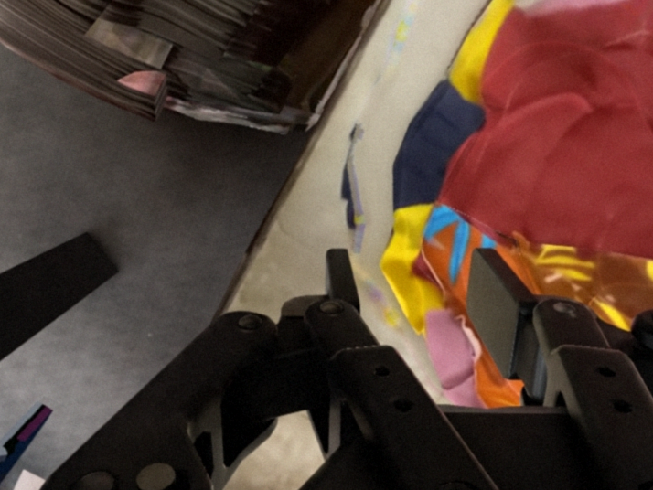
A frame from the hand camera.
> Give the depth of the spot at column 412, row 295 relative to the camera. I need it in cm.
It's 25.3 centimeters away.
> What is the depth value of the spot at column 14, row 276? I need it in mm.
Its depth is about 889 millimeters.
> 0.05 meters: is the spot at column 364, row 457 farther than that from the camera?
yes
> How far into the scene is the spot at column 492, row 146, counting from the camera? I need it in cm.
Depth: 23.1 centimeters.
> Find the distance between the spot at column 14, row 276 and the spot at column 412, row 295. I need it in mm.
I'd say 848 millimeters.
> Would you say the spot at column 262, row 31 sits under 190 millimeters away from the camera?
no
